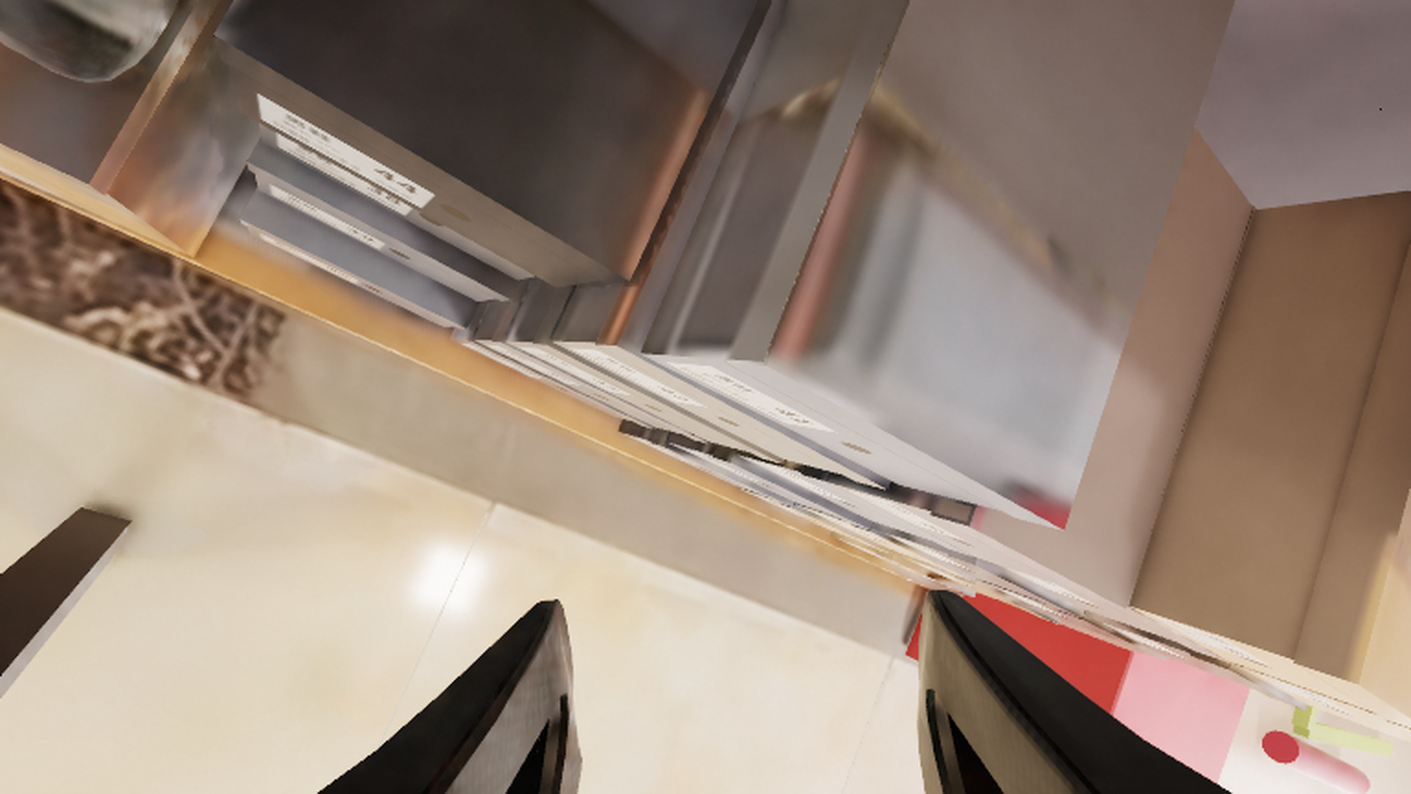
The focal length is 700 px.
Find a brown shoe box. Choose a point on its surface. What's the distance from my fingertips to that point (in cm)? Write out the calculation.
Where the fingertips would meet: pixel (738, 637), depth ≈ 9.6 cm
Brown shoe box: pixel (1274, 396), depth ≈ 48.9 cm
Forward = object depth - fingertip depth = 48.9 - 9.6 = 39.3 cm
Right of the fingertips ≈ 39.2 cm
Down from the fingertips ≈ -3.3 cm
Distance = sqrt(forward^2 + right^2 + down^2) = sqrt(39.3^2 + 39.2^2 + (-3.3)^2) = 55.6 cm
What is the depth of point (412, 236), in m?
0.511
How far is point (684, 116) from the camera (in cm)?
36.5
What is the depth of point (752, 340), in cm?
27.8
